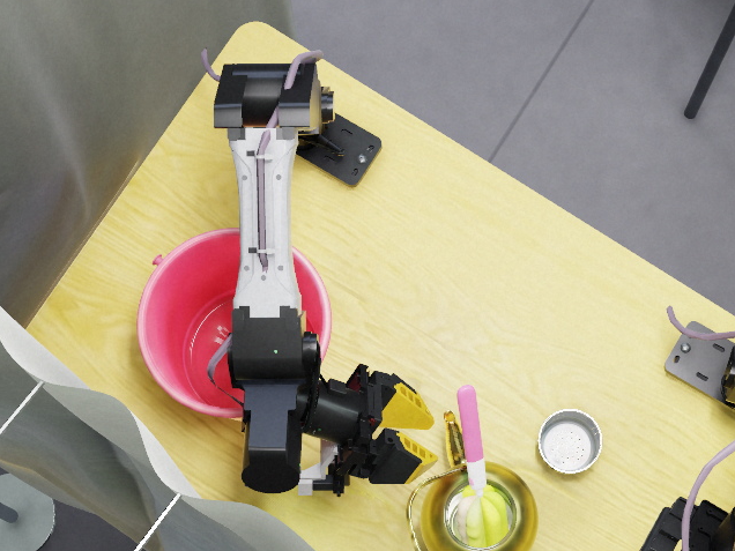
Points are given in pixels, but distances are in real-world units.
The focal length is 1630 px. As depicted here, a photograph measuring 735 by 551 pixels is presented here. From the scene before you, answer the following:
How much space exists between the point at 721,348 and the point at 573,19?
1.081 meters

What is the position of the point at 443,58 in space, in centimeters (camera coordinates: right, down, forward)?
(13.1, -37.5, 281.8)

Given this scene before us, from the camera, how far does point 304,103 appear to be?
1.526m

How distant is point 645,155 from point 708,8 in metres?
0.295

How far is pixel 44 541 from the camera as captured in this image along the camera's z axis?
8.544ft

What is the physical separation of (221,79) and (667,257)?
1.310 m

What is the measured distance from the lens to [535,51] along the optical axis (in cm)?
281.5

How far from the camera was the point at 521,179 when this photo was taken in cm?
275.2

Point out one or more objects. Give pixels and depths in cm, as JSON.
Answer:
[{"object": "silver metal strainer", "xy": [564, 423], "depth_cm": 188.6}, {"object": "gold metal pitcher", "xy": [517, 544], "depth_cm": 176.8}, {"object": "yellow sponge brush", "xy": [481, 522], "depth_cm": 177.4}]

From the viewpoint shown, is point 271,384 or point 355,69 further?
point 355,69

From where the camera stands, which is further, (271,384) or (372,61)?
(372,61)

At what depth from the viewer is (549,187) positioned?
2747mm

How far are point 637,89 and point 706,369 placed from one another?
100.8cm

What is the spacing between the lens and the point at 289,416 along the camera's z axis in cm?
158.5

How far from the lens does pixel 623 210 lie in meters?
2.731

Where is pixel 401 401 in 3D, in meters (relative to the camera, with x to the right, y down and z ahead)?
(0.035, 0.130, 1.682)

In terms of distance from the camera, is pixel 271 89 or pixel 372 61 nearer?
pixel 271 89

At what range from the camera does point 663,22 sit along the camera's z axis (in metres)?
2.821
